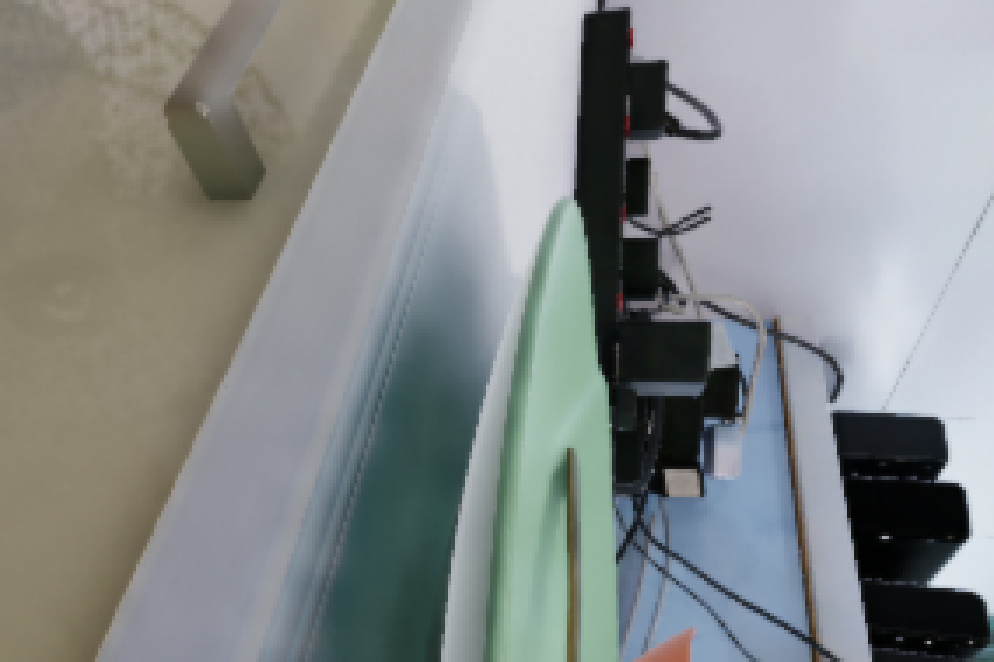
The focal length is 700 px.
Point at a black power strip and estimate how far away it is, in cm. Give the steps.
Location: (607, 85)
Endpoints: (607, 10), (661, 395)
Apparent size = √((661 − 607)² + (395 − 10)²) = 389 px
Real size ≈ 24.9 cm
Depth = focal length × real size / apparent size = 700 × 24.9 / 389 = 44.8 cm
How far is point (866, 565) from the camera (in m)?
0.726
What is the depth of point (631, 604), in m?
0.676
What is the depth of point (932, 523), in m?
0.666
